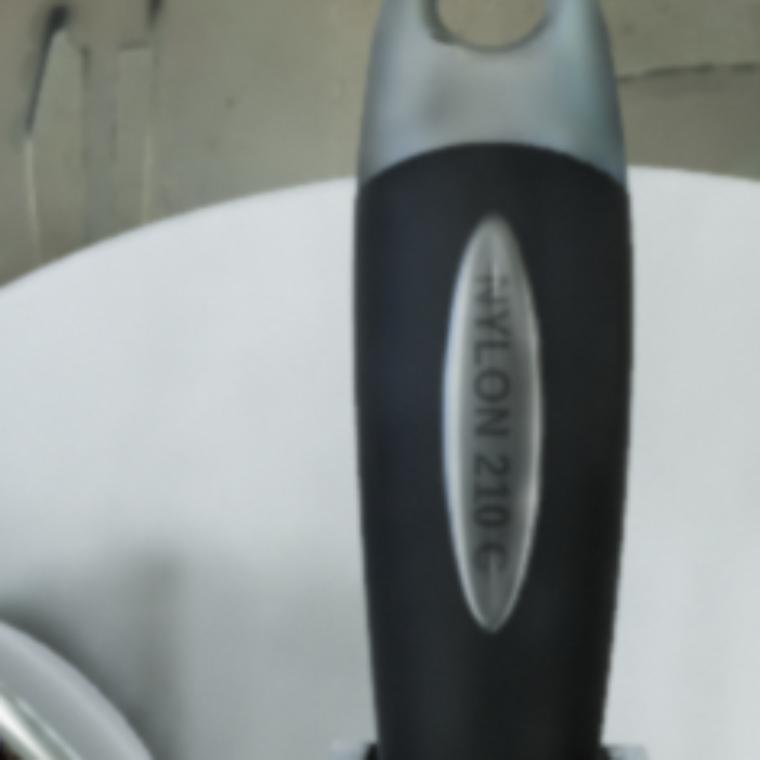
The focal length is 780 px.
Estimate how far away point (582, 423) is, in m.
0.072
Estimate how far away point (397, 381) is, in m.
0.073
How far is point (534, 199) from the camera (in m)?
0.070
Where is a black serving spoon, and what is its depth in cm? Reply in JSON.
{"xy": [521, 190], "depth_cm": 7.0}
